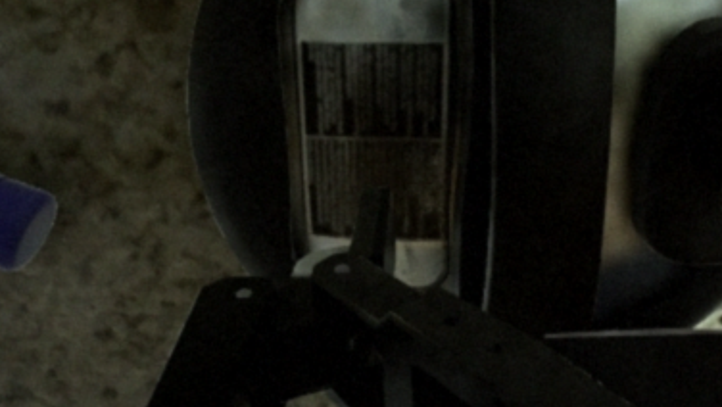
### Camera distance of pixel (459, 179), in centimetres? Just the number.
19.2

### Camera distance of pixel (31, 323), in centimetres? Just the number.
30.2

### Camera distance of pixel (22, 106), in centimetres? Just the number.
25.4

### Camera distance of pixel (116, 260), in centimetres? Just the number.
28.4

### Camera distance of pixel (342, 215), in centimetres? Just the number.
20.8

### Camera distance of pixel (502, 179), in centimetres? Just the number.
13.9

